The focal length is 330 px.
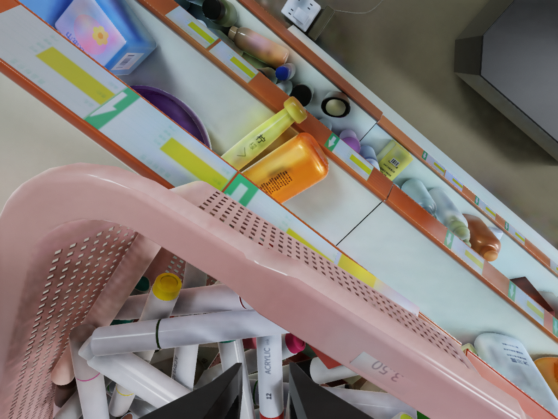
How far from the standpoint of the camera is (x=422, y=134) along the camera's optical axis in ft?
3.645

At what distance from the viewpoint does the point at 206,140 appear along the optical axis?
530 millimetres

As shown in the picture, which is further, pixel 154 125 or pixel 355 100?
pixel 355 100

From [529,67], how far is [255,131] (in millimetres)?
716

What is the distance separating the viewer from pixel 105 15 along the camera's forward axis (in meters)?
0.444

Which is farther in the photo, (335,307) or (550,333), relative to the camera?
(550,333)

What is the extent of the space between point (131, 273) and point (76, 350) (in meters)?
0.049

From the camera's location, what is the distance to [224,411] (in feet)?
0.366

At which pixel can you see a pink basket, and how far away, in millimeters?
[108, 199], 97 millimeters

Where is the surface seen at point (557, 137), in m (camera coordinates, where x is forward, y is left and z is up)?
(0.829, -0.701, 0.180)

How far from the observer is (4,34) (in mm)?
190

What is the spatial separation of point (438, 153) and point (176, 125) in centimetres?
107.4

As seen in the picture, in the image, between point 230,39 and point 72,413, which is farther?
point 230,39

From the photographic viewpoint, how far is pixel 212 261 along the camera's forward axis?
100 mm

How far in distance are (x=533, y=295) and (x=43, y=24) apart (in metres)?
1.357

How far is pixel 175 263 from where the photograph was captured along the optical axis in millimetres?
220

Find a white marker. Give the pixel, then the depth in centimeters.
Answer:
(168, 298), 15.7 centimeters

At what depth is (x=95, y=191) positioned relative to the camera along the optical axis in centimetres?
9.6

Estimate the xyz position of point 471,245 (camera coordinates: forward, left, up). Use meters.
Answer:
(0.962, -0.562, -0.106)

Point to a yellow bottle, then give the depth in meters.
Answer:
(259, 139), 0.503 meters
